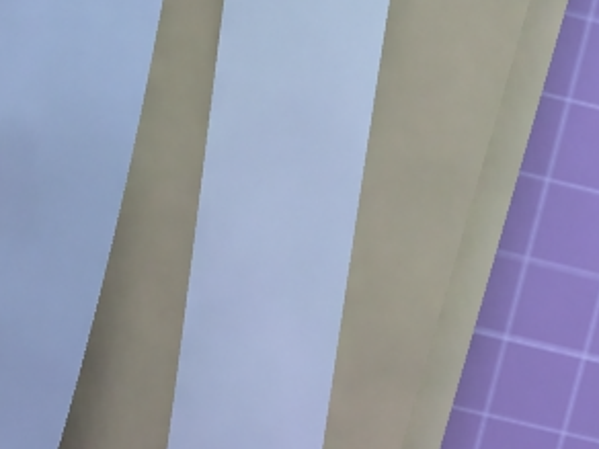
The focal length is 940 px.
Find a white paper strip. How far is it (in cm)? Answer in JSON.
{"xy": [263, 392], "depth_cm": 11.3}
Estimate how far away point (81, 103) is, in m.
0.110
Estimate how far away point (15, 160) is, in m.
0.110
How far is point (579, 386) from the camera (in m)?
0.119
